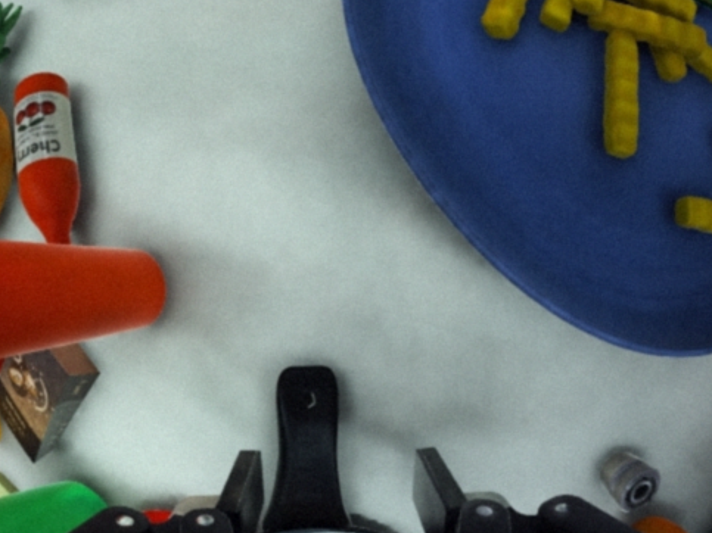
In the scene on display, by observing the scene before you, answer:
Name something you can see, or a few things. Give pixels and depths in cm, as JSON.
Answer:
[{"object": "small printed box", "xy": [21, 392], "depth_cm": 14.5}, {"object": "small red bottle", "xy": [34, 131], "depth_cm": 13.1}, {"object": "small grey knob", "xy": [616, 471], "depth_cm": 12.4}, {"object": "red ketchup bottle", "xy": [42, 287], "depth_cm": 8.6}, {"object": "yellow toy food", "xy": [619, 68], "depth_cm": 11.3}]

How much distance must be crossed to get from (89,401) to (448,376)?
170 millimetres

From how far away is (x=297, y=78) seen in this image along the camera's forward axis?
0.484ft

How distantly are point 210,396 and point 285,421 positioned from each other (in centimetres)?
4.0

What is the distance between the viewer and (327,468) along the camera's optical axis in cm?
13.5

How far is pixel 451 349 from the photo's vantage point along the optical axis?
143mm

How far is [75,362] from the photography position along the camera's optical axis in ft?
0.492

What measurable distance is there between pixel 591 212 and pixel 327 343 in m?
0.110

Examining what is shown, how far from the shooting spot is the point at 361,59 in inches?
4.18

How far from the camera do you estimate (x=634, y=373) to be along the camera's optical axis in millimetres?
134

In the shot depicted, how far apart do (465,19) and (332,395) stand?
0.498 ft

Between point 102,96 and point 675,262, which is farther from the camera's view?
point 102,96

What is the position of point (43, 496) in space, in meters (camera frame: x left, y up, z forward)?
(0.149, -0.119, 0.130)

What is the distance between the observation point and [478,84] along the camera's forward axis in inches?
5.16

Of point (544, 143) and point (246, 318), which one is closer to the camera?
point (544, 143)

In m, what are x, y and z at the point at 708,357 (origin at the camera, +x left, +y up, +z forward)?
(-0.162, -0.045, 0.130)

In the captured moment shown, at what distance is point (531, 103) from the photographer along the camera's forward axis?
0.129 meters

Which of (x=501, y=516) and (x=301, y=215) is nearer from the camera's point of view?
(x=501, y=516)
